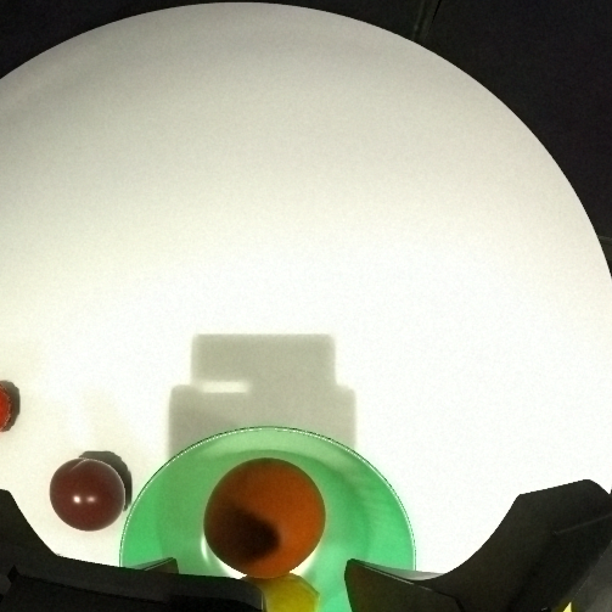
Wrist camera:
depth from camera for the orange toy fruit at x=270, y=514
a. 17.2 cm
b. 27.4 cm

a.

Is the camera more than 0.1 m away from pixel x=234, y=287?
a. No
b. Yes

b.

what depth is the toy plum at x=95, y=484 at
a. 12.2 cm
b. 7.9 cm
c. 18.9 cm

c.

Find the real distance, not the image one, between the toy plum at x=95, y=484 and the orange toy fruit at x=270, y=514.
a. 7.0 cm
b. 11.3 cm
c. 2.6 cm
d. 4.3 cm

b.

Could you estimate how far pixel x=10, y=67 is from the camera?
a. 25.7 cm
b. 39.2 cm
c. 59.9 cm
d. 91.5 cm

c.

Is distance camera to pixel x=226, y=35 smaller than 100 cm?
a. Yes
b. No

a.

